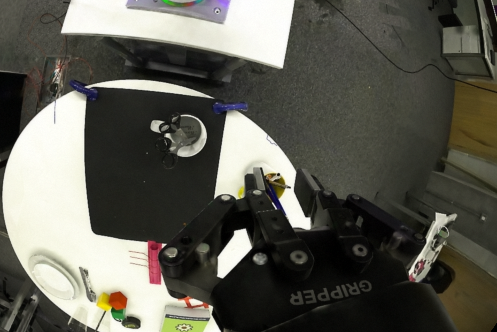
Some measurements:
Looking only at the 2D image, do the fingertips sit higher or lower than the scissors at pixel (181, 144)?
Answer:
lower
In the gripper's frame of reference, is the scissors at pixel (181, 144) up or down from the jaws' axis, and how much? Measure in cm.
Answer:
down: 6.2 centimetres
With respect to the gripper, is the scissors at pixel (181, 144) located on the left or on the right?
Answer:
left
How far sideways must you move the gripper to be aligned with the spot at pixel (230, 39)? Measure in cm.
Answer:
left: 4.8 centimetres
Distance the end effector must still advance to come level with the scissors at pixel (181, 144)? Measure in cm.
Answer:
28.3 centimetres
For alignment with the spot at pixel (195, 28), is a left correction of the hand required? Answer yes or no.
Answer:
yes
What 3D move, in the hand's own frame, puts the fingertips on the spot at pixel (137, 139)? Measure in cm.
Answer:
left: 28.3 centimetres, down: 6.4 centimetres, forward: 33.1 centimetres
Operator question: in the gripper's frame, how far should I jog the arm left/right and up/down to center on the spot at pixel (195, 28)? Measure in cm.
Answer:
left: 13.1 centimetres, up: 20.3 centimetres
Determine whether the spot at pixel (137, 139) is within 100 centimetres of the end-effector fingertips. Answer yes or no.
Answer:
yes
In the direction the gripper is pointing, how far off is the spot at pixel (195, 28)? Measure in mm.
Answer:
374 millimetres
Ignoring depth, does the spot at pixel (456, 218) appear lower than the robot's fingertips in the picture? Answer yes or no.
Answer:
yes
